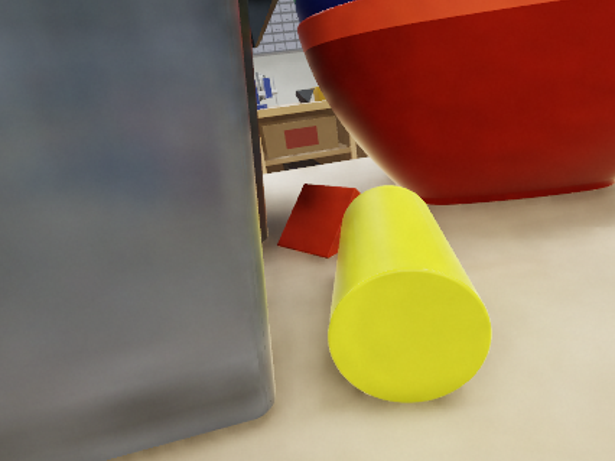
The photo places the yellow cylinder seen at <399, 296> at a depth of 6.4 cm.
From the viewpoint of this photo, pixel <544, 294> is 10.1 cm away.
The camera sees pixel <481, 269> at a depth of 11.9 cm.
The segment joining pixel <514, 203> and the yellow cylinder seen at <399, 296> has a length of 13.9 cm.
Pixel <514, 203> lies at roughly 17.4 cm from the camera.
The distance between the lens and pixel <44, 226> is 5.3 cm.
